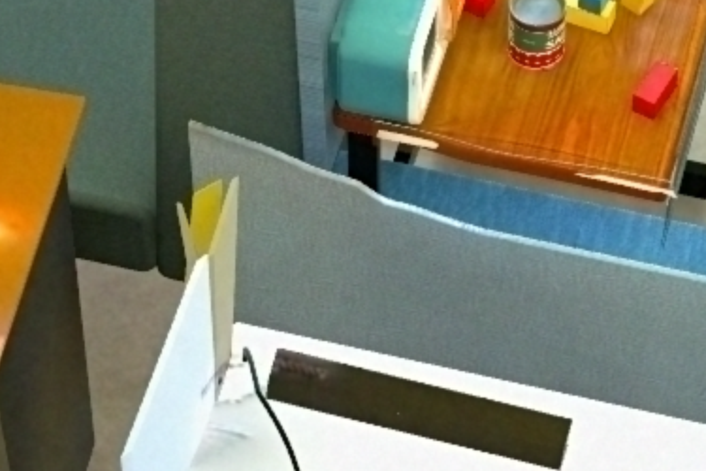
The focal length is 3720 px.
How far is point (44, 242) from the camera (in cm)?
434.3
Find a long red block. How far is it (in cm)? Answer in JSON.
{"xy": [657, 74], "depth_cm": 433.0}
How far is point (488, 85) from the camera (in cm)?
434.9
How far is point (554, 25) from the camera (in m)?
4.312
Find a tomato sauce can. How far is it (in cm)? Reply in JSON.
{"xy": [545, 2], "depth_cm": 434.0}
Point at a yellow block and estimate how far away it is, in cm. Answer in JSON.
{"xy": [599, 25], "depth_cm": 439.7}
